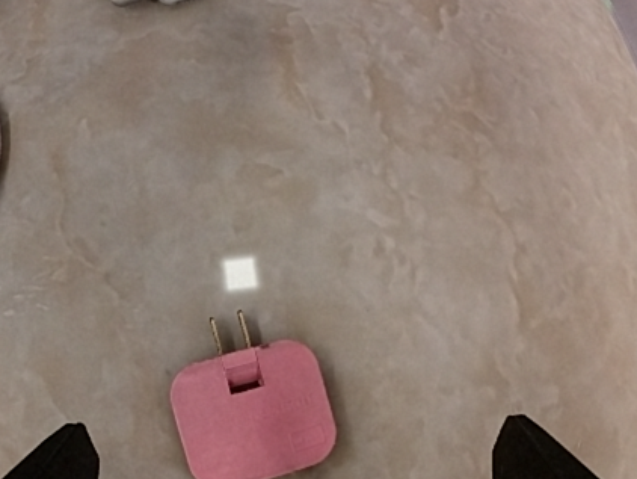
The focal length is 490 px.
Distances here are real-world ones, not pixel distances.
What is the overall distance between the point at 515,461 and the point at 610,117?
1.097 feet

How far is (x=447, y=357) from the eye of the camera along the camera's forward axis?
0.787ft

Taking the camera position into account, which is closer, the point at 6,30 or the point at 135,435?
the point at 135,435

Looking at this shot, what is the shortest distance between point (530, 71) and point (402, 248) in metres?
0.18

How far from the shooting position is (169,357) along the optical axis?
0.20 m

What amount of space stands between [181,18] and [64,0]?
7.4 centimetres

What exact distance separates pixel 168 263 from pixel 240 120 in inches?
3.26

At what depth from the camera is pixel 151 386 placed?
0.655 ft

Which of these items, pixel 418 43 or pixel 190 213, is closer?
pixel 190 213

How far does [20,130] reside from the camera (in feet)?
0.70

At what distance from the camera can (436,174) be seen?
0.27 metres

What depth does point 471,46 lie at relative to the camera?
0.30m

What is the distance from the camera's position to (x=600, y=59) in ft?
1.14

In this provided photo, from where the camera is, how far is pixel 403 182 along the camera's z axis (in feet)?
0.85

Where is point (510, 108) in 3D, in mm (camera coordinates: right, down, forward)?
(126, -87, 297)

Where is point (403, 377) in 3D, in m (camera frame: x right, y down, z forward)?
(0.043, 0.067, 0.231)

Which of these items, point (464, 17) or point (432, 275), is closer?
point (432, 275)
